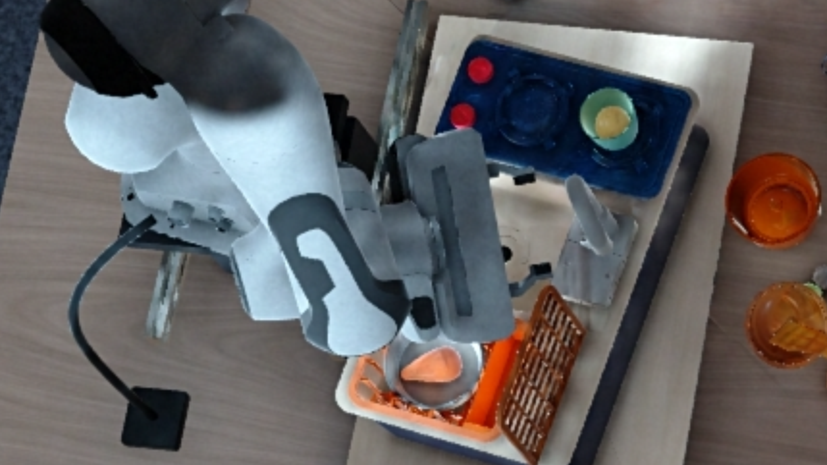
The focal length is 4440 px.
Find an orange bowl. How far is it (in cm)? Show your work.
Position in the image: (741, 190)
Endpoints: (724, 200), (820, 200)
Apparent span = 820 - 724 = 96 px
Actual span: about 9.5 cm
Distance = focal length * actual span / apparent span = 4440 * 9.5 / 96 = 439.4 cm
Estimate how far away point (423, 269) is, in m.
4.100
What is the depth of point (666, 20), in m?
4.431
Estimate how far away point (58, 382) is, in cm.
445.8
